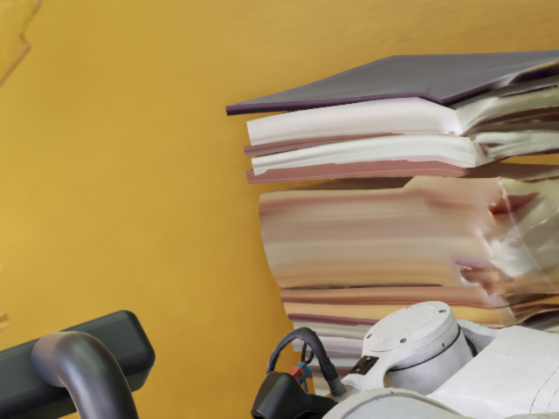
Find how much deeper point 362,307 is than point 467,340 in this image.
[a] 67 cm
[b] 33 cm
b
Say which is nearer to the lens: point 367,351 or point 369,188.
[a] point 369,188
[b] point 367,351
b
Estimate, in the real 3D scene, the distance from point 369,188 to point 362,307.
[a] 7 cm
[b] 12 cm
b
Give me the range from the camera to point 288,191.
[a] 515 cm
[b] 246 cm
b
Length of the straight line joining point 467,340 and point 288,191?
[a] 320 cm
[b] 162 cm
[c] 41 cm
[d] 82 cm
c
